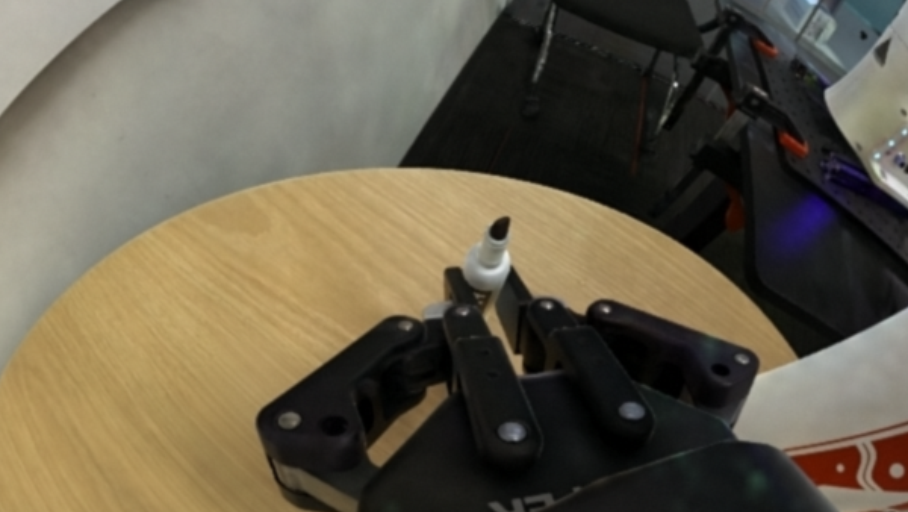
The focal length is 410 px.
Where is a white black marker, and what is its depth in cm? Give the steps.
Location: (481, 261)
Edges: (466, 255), (507, 274)
Size in the image = √((507 - 466)² + (274 - 255)²) = 45 px
Physical size ≈ 1.6 cm
Distance = focal length · physical size / size in the image = 410 · 1.6 / 45 = 14.6 cm
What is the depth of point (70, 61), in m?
0.21
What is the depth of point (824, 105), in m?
0.35
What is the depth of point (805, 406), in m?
0.11
